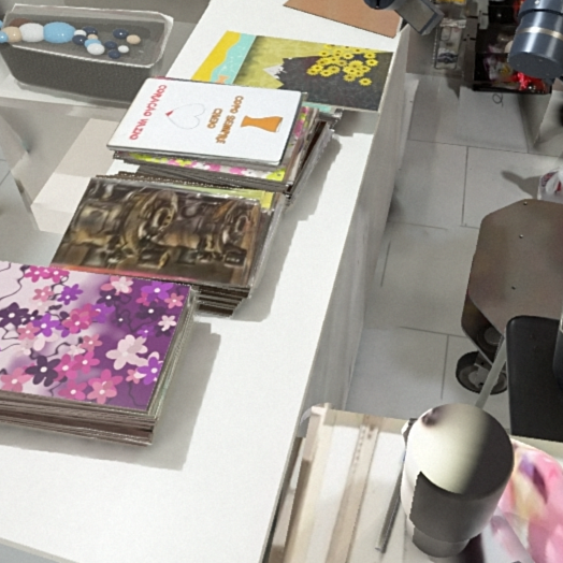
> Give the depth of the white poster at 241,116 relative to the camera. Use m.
1.29m
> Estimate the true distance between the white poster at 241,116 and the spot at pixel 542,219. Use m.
1.16m
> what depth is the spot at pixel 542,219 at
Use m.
2.10m
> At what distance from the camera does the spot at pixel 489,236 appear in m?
2.07m
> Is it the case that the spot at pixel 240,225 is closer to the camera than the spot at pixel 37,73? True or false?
True
